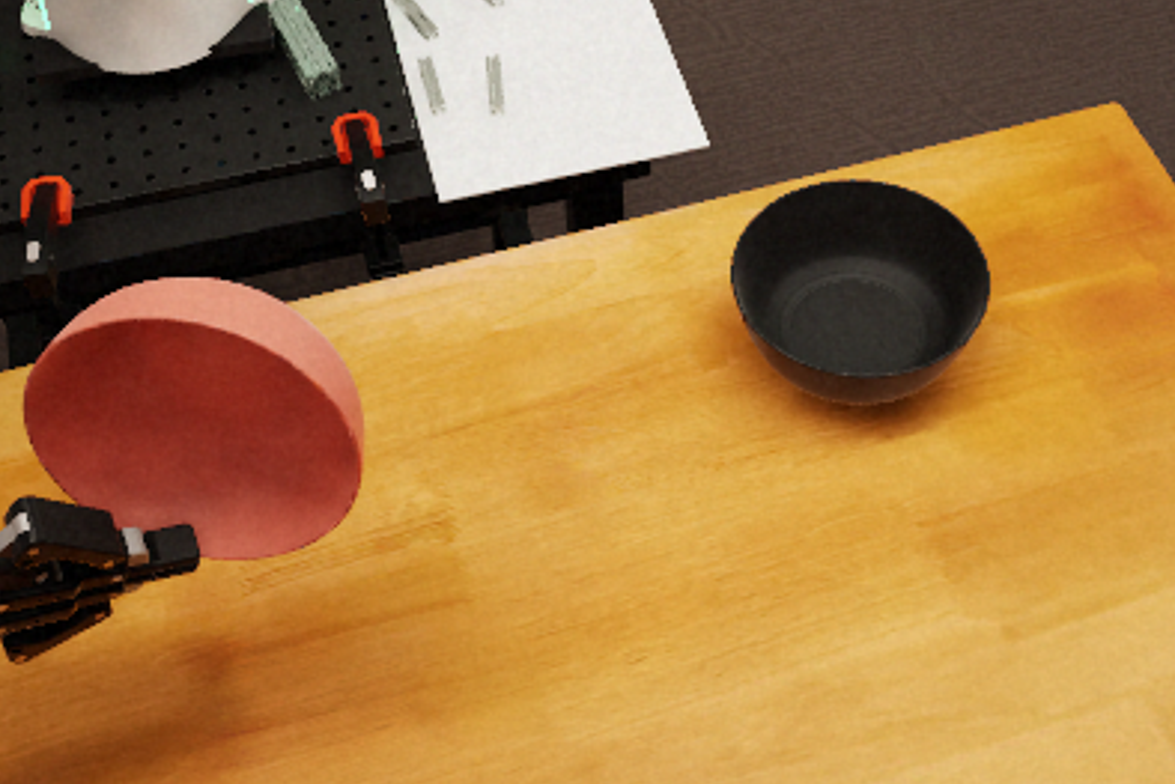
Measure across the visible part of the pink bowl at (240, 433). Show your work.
Actual size ~ 16.9 cm
Edge pixels: (35, 360), (363, 466)
Size in the image = sqrt((363 - 35)**2 + (466 - 360)**2) = 345 px
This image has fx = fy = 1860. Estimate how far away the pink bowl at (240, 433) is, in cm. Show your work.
Distance = focal length * actual size / size in the image = 1860 * 16.9 / 345 = 91.1 cm
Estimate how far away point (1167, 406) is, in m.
1.220
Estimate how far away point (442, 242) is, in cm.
229.5
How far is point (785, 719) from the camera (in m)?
1.072
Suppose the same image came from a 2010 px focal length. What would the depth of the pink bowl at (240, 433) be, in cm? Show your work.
Distance = focal length * actual size / size in the image = 2010 * 16.9 / 345 = 98.5 cm
